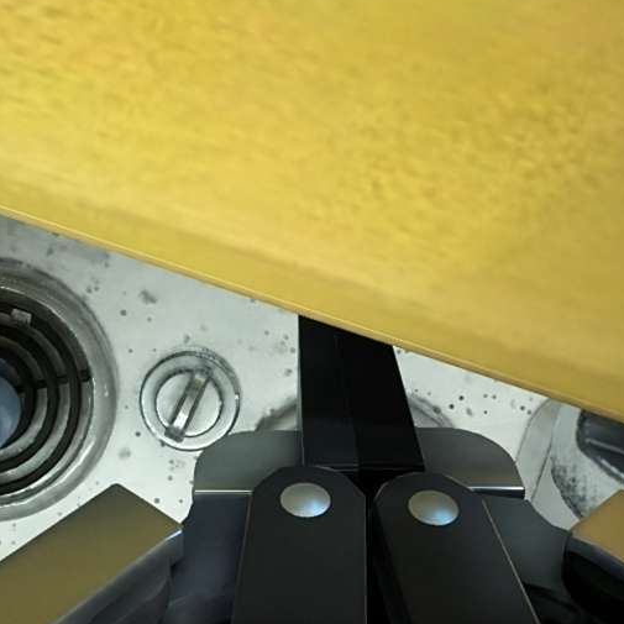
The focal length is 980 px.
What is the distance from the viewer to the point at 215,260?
0.099 meters

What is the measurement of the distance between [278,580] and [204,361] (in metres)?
0.430

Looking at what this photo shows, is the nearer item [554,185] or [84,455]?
[554,185]

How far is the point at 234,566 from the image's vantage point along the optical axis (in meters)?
0.096

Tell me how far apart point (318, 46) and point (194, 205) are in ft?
0.067

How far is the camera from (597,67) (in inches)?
3.94

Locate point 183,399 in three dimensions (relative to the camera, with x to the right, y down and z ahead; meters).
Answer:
(-0.066, 0.045, 0.501)

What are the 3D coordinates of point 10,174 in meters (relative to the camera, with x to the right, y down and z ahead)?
(-0.031, -0.014, 0.098)

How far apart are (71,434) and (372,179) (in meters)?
0.427

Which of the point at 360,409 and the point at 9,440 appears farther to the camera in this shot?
the point at 9,440

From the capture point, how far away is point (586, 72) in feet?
0.328

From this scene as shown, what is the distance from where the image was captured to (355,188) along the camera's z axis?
0.100 meters

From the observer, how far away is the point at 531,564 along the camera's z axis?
0.319 feet

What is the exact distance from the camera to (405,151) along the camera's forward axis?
0.100 metres

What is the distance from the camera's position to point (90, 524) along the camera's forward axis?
93 millimetres

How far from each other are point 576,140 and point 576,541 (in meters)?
0.039

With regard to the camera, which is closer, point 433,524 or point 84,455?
point 433,524

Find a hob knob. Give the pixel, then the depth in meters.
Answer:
(192, 403), 0.500 meters
